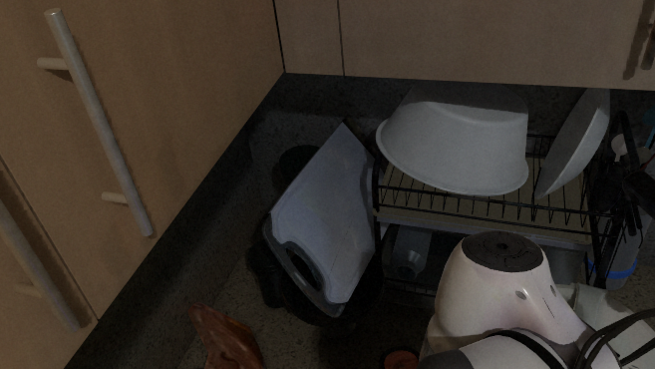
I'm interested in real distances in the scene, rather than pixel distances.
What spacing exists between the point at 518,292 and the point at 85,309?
0.365 meters

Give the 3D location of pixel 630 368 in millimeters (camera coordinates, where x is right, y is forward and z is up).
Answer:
(423, 734, -257)

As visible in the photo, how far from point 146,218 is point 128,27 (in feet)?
0.548

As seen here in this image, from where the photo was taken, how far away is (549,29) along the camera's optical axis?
2.115 feet

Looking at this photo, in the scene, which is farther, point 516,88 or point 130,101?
point 516,88

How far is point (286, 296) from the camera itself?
100.0 centimetres

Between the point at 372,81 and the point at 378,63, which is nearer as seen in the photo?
the point at 378,63

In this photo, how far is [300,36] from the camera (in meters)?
0.748

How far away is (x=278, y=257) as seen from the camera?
880 mm

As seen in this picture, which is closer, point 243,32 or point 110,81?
point 110,81

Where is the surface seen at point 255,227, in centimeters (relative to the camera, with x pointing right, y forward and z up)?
(-19.4, 139.0, -11.7)

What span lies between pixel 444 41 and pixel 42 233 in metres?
0.533

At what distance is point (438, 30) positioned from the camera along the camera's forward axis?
68.5 centimetres

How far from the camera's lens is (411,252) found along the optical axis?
1.033 m

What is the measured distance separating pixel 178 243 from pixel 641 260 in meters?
1.013

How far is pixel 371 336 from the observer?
3.606 feet

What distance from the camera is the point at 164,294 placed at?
39.63 inches
